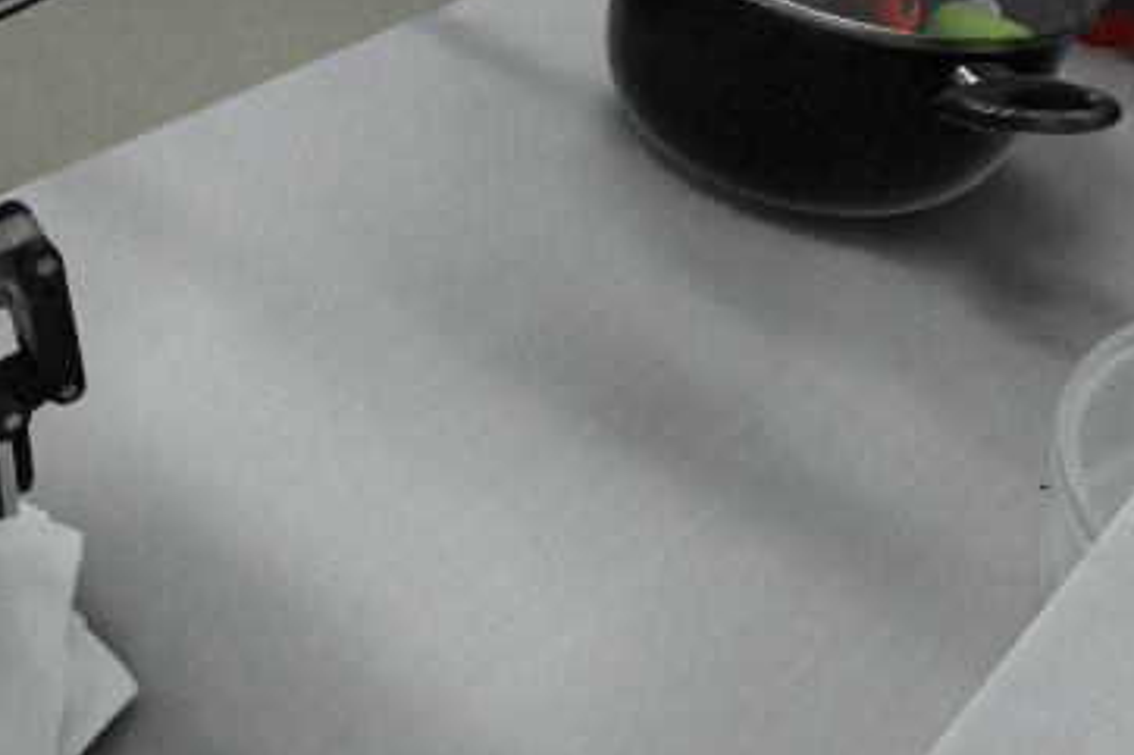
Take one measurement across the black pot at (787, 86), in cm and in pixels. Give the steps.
True size ≈ 22.1 cm
Opposite edges: (606, 15), (1011, 148)
Size in the image = √((1011 − 606)² + (148 − 15)²) = 426 px
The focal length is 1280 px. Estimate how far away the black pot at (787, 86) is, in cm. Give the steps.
Depth = focal length × true size / size in the image = 1280 × 22.1 / 426 = 66.4 cm
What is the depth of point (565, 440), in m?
0.555
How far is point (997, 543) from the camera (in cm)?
54.0
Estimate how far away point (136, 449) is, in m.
0.525
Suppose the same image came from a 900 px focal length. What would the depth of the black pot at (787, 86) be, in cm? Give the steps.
Depth = focal length × true size / size in the image = 900 × 22.1 / 426 = 46.7 cm
